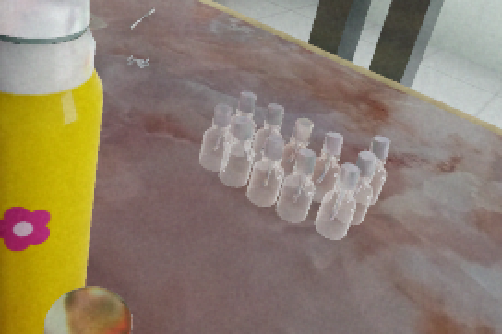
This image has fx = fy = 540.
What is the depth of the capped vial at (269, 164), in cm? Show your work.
Actual span ~ 5.0 cm
Edge pixels: (259, 206), (276, 136)
Span in the image = sqrt((276 - 259)**2 + (206 - 136)**2) = 72 px
Distance = focal length * actual span / span in the image = 540 * 5.0 / 72 = 37.5 cm
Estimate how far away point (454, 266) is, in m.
0.346
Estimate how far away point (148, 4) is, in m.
0.679
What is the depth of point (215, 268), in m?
0.307
